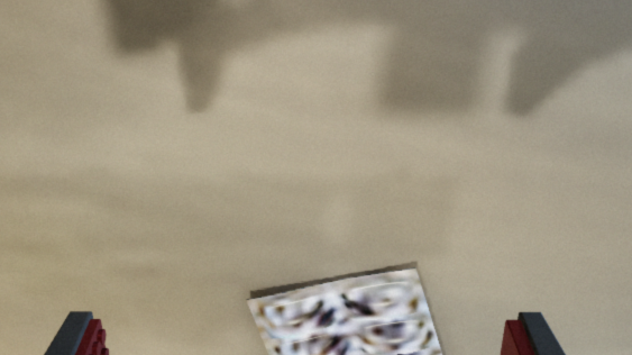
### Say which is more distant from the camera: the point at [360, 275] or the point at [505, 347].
The point at [360, 275]

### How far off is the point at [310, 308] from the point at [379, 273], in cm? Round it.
About 3 centimeters

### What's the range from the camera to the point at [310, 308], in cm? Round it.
About 27 centimeters

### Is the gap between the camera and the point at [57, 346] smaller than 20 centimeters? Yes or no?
Yes

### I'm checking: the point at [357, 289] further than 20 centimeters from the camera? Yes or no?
Yes

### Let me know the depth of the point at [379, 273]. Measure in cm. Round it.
About 26 centimeters

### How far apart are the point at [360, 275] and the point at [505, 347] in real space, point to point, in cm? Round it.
About 11 centimeters

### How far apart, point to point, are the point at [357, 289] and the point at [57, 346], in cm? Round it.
About 14 centimeters

